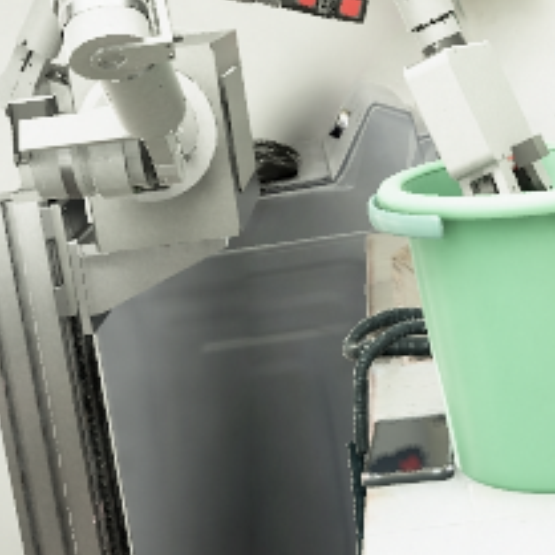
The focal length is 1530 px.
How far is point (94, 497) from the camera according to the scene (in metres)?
2.097

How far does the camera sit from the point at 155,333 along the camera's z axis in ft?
9.301

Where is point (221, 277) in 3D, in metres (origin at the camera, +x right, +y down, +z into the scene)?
(-0.101, 0.000, 2.811)

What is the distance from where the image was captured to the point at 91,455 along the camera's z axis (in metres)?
2.086

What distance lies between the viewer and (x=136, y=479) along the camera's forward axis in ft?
9.479

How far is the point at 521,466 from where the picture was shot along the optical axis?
138.2 cm

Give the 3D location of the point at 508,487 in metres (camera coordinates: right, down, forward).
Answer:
(0.212, 0.193, 1.399)

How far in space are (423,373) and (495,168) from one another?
1.693ft

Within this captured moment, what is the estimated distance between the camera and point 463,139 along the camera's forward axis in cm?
136.3

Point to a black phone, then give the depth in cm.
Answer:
[407, 439], 156.5 cm

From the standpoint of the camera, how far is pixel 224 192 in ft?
6.242

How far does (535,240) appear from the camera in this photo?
1.308 metres
